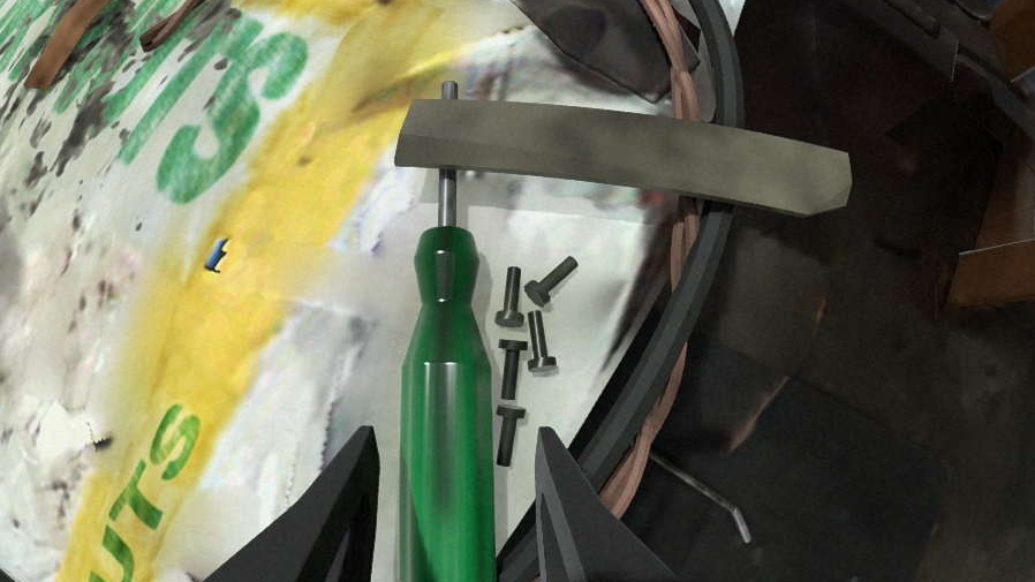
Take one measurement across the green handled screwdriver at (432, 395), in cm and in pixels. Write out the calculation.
True size ≈ 2.3 cm
Opposite edges: (400, 395), (492, 395)
Apparent size = 492 − 400 = 92 px
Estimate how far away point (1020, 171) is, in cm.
32.6
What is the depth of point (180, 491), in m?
0.145
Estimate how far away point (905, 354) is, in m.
0.504
